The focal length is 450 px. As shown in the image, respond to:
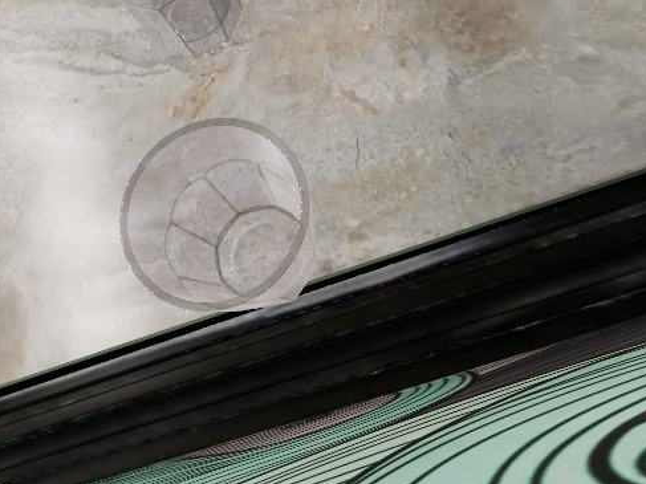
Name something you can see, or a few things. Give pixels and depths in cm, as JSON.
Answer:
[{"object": "clear small glass", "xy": [242, 244], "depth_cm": 26.5}]

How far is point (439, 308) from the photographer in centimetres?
30.0

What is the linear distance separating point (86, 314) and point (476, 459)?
257mm

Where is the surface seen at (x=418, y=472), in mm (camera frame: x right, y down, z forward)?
(24, 59, 110)

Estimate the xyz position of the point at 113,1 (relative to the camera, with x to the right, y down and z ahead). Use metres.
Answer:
(-0.157, -0.176, 0.335)

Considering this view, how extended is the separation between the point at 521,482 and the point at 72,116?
347 mm

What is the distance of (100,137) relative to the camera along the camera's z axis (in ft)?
1.013

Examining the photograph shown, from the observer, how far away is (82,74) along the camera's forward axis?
1.062ft

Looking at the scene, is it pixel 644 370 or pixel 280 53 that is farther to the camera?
pixel 280 53

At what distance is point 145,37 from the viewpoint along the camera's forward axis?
12.72 inches

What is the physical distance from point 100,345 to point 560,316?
0.293 m

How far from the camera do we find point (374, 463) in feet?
0.434

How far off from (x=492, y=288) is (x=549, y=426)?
0.610ft

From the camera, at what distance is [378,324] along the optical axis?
11.70 inches

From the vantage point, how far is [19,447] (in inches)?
12.31

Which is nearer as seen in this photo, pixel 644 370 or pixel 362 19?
pixel 644 370

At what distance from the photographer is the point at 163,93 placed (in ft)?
1.016

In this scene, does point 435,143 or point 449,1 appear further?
point 449,1
